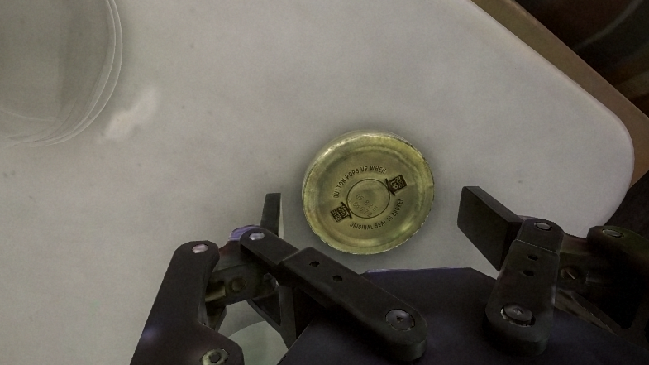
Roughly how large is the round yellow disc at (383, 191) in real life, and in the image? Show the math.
Actual span ≈ 6.5 cm
Opposite edges: (301, 191), (434, 191)
Span in the image = 434 − 301 = 133 px
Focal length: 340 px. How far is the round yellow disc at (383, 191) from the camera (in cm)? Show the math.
Depth = focal length × actual span / span in the image = 340 × 6.5 / 133 = 16.6 cm
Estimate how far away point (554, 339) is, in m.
0.074
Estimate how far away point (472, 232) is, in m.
0.150
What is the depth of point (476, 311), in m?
0.082
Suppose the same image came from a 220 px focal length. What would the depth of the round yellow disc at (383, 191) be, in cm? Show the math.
Depth = focal length × actual span / span in the image = 220 × 6.5 / 133 = 10.8 cm
